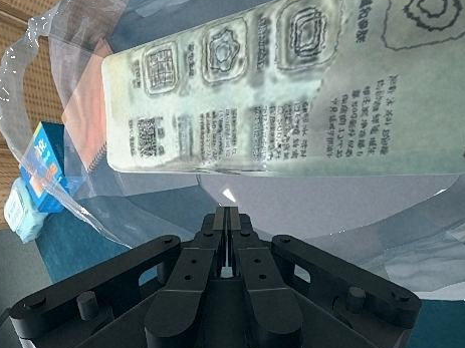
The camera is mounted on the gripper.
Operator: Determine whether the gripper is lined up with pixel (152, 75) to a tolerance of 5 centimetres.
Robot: No
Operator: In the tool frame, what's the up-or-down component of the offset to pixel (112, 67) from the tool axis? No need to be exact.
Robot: Up by 10 centimetres
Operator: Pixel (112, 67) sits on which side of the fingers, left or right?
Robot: Left
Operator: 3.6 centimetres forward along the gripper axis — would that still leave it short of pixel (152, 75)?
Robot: Yes
